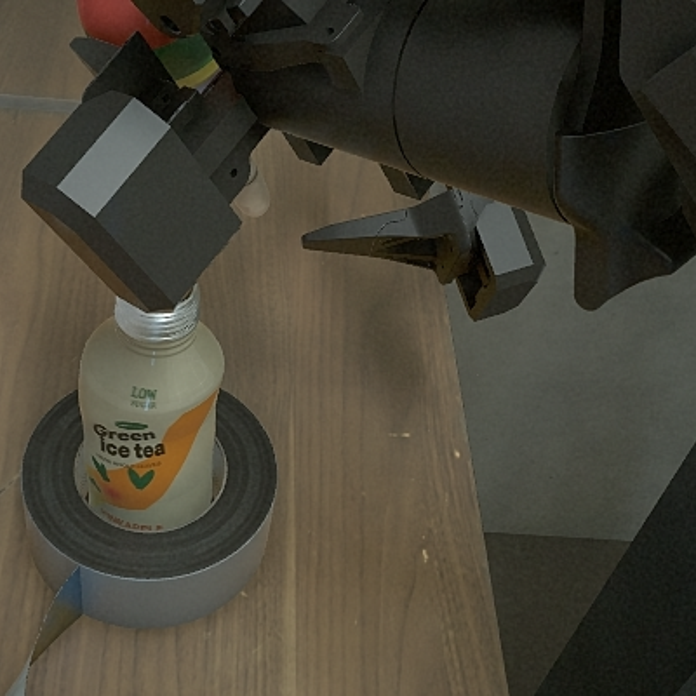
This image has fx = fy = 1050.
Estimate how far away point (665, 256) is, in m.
0.247
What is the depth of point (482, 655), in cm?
54.5
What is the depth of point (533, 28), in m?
0.236
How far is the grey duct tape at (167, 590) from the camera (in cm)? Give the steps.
Actual size ≈ 12.0 cm
Edge pixels: (28, 536), (264, 552)
Size in the image = √((264 − 28)² + (552 − 536)²) = 237 px
Distance from the camera = focal length × actual size ÷ size in the image = 1050 × 12.0 ÷ 237 = 53.2 cm
